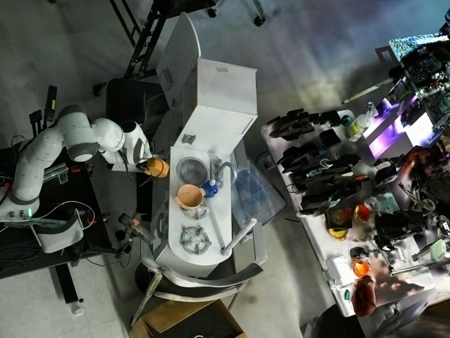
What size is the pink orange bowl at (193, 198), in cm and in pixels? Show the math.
Real size ≈ 12.0 cm
Edge pixels: (178, 190), (201, 202)
Apparent size = √((201 − 178)² + (202 − 190)²) = 26 px
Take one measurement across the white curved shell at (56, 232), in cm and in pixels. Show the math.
Real size ≈ 20.6 cm
Edge pixels: (36, 240), (81, 223)
Apparent size = √((81 − 36)² + (240 − 223)²) = 48 px
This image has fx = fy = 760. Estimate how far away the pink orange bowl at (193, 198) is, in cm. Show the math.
Distance from the camera = focal length × real size / apparent size = 760 × 12.0 / 26 = 350.8 cm
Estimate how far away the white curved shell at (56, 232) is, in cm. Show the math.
Distance from the camera = focal length × real size / apparent size = 760 × 20.6 / 48 = 326.2 cm
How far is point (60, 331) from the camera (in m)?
3.967
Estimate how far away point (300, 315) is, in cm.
445.8
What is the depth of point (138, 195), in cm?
395.3
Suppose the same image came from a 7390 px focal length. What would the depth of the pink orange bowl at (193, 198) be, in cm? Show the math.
Distance from the camera = focal length × real size / apparent size = 7390 × 12.0 / 26 = 3410.8 cm
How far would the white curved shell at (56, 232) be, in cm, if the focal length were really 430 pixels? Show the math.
Distance from the camera = focal length × real size / apparent size = 430 × 20.6 / 48 = 184.5 cm
